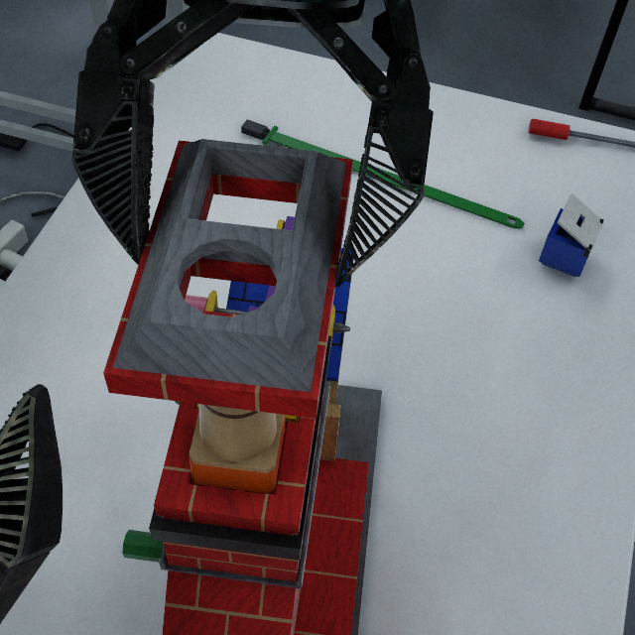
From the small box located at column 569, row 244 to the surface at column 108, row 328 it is 435 millimeters.
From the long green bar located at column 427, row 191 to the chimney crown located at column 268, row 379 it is 631 millimeters.
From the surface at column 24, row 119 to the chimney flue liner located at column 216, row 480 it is 1887 millimeters.
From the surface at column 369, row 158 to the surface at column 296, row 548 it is 198 millimeters.
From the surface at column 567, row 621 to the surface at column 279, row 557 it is 320 millimeters.
